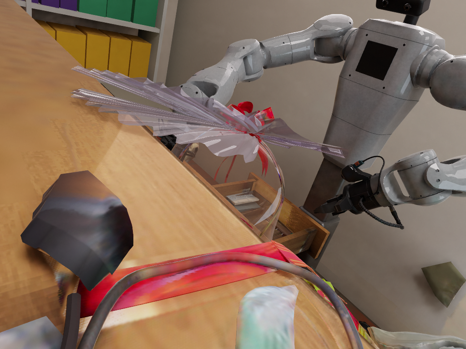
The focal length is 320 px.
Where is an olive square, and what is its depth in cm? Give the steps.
Position in the image: (441, 281)
Endpoints: (431, 289), (457, 269)
Size in the image = √((457 − 431)² + (289 − 269)²) = 33 px
True size ≈ 14.1 cm
Distance from the camera = focal length × true size / size in the image = 320 × 14.1 / 33 = 136.7 cm
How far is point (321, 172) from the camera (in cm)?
106.4
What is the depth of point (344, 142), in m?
0.968
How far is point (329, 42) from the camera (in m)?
0.975
